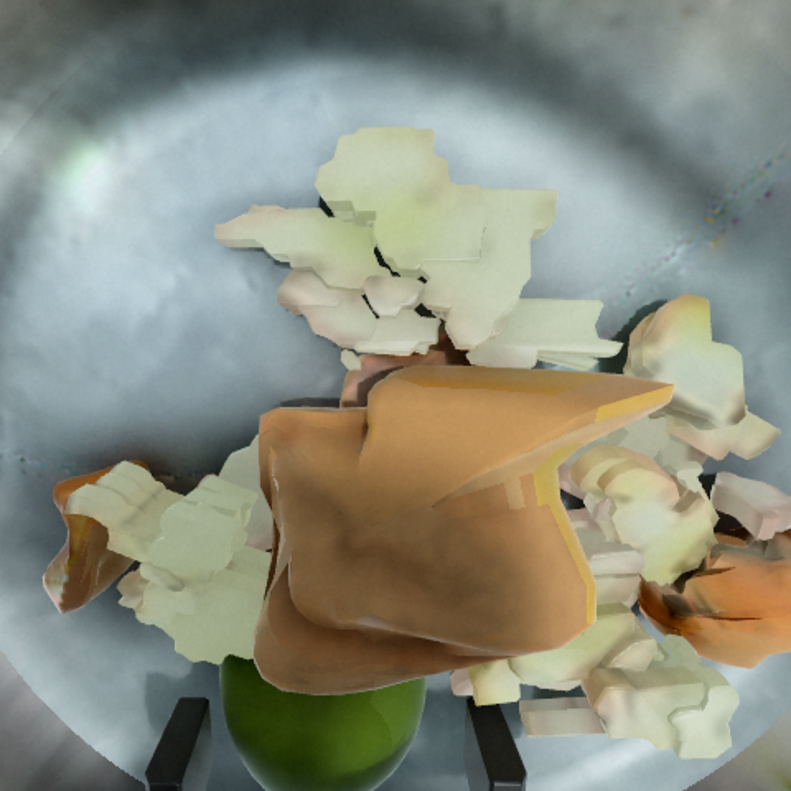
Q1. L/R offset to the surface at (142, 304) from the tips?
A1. 0.042 metres left, more or less.

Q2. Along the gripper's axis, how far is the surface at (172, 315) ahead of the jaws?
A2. 0.010 metres along the approach axis.

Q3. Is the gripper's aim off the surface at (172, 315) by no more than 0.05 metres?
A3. no

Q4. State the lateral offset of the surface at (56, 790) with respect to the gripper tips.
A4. About 0.074 metres left.

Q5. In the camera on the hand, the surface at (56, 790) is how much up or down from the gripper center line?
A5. Should be 0.025 metres down.

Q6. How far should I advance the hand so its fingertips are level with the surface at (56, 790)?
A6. Looks like 0.006 metres.

